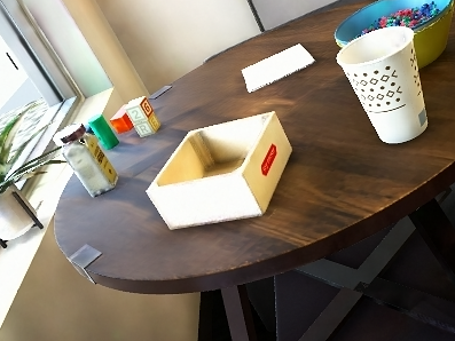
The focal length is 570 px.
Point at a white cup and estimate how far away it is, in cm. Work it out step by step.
Position in the image: (382, 81)
Endpoints: (372, 30), (390, 142)
Apparent span = sqrt((390 - 372)**2 + (142 - 30)**2) = 113 px
True span ~ 13.3 cm
Depth = focal length * true span / apparent span = 570 * 13.3 / 113 = 67.1 cm
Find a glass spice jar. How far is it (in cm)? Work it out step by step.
Position in the image: (93, 163)
Endpoints: (74, 140), (108, 192)
Apparent span = sqrt((108 - 74)**2 + (192 - 140)**2) = 62 px
True span ~ 9.3 cm
Depth = focal length * true span / apparent span = 570 * 9.3 / 62 = 85.5 cm
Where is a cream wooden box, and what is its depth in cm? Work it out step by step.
Position in the image: (230, 169)
Endpoints: (145, 192), (288, 158)
Apparent span = sqrt((288 - 145)**2 + (192 - 158)**2) = 147 px
True span ~ 17.8 cm
Depth = focal length * true span / apparent span = 570 * 17.8 / 147 = 69.0 cm
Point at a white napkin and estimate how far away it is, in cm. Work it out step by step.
Position in the image: (284, 60)
Endpoints: (245, 81), (308, 53)
Apparent span = sqrt((308 - 245)**2 + (81 - 53)**2) = 69 px
True span ~ 12.3 cm
Depth = focal length * true span / apparent span = 570 * 12.3 / 69 = 101.6 cm
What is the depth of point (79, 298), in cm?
134.9
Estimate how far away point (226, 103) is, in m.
0.989
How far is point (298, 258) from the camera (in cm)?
58.1
